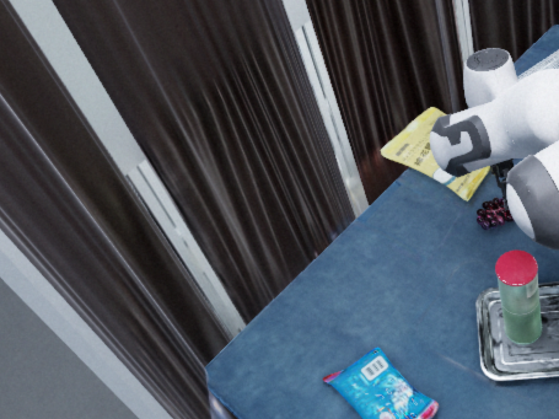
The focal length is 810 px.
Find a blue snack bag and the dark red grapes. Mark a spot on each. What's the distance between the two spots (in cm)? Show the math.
Blue snack bag: pixel (377, 382), depth: about 140.9 cm
Dark red grapes: pixel (493, 215), depth: about 160.4 cm
Gap across the image: about 36.0 cm
Depth gap = 160.4 - 140.9 = 19.5 cm
Total distance = sqrt(gap across the image^2 + depth gap^2) = sqrt(36.0^2 + 19.5^2) = 40.9 cm
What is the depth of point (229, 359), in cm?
153.2
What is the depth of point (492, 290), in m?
1.508
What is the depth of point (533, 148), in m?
0.970
